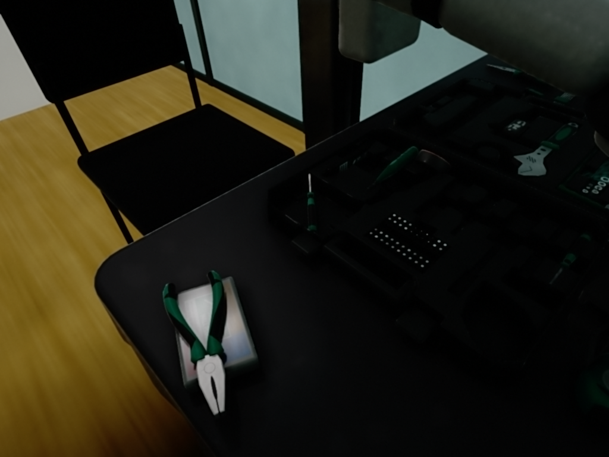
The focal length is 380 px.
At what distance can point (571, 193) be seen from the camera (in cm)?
51.0

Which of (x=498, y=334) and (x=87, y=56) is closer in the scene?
(x=498, y=334)

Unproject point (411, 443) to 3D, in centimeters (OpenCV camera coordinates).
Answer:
(9.3, 18.6, 33.1)

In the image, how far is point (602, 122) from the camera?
0.241m

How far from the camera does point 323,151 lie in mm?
661

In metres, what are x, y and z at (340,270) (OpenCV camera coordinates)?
(0.044, 0.052, 0.471)

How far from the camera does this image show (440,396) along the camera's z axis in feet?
1.175

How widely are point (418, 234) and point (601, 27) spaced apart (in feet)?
0.908

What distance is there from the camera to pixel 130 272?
0.481 m

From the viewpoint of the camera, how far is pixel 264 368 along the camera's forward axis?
384 mm

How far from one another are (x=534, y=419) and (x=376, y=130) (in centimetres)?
45.8

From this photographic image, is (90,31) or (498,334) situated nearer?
(498,334)

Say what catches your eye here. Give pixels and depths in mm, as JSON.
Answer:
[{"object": "adjustable wrench", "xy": [527, 169], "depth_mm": 550}, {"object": "green voltage tester pen", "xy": [406, 157], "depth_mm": 569}, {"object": "green handled combination pliers", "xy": [212, 380], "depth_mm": 345}]

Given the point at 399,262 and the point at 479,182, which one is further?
the point at 479,182

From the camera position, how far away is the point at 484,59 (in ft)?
3.026

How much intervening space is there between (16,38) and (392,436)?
1228 millimetres

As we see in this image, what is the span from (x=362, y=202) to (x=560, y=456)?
1.083 ft

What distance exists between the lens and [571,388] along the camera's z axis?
359mm
